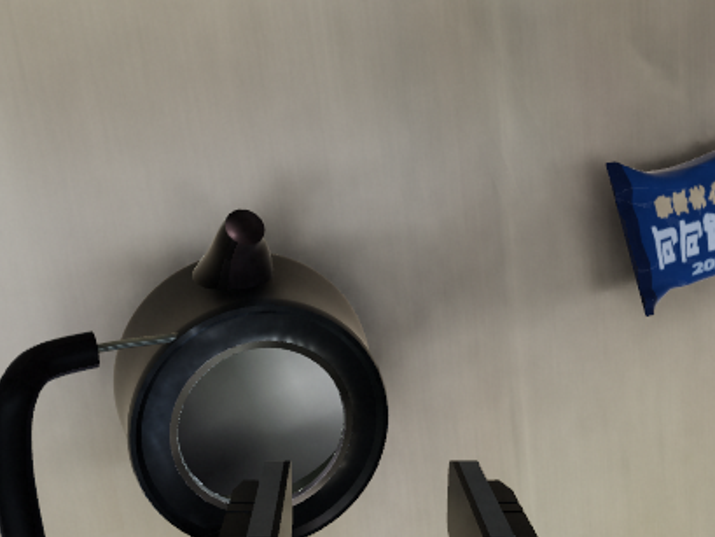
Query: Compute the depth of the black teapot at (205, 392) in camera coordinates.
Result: 0.247 meters
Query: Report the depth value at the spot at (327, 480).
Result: 0.222 meters
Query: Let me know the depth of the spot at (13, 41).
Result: 0.223 meters
